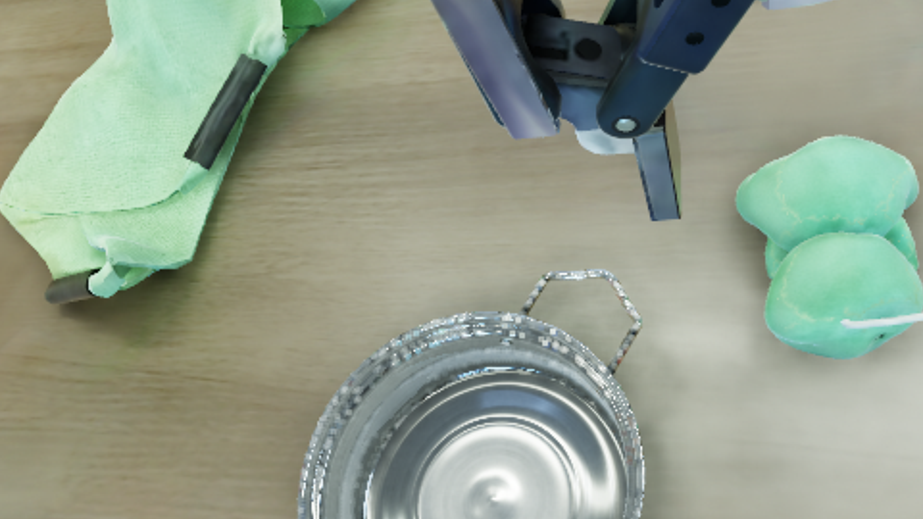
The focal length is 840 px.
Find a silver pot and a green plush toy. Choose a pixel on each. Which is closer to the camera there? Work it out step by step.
Silver pot: at (477, 510), depth ≈ 25.4 cm
Green plush toy: at (870, 273), depth ≈ 21.8 cm
Depths: 21.8 < 25.4
Answer: green plush toy
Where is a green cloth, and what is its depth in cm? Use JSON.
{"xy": [106, 164], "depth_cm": 35.7}
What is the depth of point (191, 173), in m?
0.34
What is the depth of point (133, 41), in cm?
36.2
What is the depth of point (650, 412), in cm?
25.3
